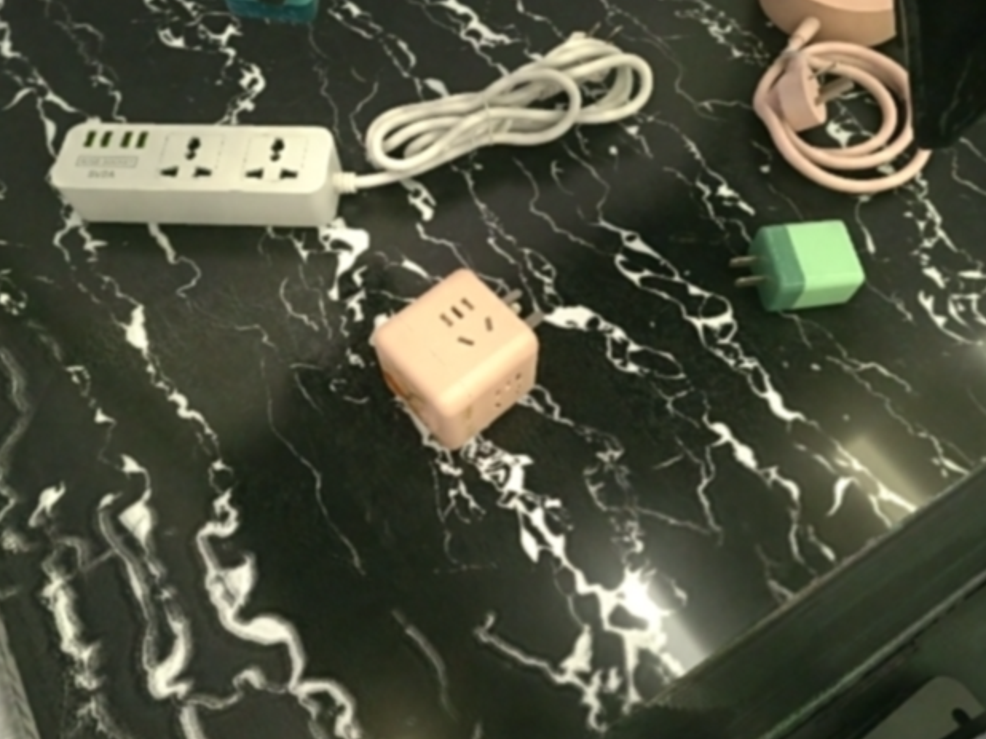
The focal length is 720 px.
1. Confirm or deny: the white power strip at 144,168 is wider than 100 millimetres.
No
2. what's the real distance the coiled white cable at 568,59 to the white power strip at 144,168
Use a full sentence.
The vector from the coiled white cable at 568,59 to the white power strip at 144,168 has a length of 252 millimetres.
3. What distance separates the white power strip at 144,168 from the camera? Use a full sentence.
The scene depth at the white power strip at 144,168 is 411 millimetres.
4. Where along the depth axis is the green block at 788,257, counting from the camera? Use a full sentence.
The distance between the lens and the green block at 788,257 is 373 millimetres.
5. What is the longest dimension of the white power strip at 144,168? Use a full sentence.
Judging from the image, the white power strip at 144,168 is about 172 millimetres long.
